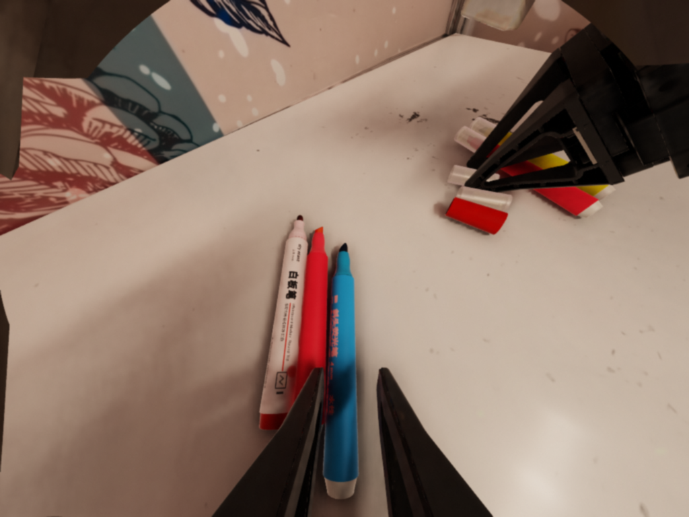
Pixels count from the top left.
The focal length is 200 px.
- Looking at this photo, what's the depth of the red pen cap at pixel (492, 220)?
- 5.7 inches.
- dist the red pen cap at pixel (492, 220) to the spot at pixel (672, 332)?
- 4.5 inches.
- What depth would a depth sensor at the camera report for the blue pen at pixel (342, 328)?
- 4.3 inches.
- does the clear pen cap at pixel (459, 177) sit further than 13 inches away from the lens
- No.
- How far away from the viewer does the spot at pixel (26, 470) sit?
- 3.8 inches.
- Which lies at a shorter distance from the camera: the spot at pixel (169, 138) or the spot at pixel (261, 438)?
- The spot at pixel (261, 438).
- is the spot at pixel (336, 209) closer than 4 inches to the camera
- No.
- Need depth of the spot at pixel (402, 11) from the camera.
- 14.2 inches.
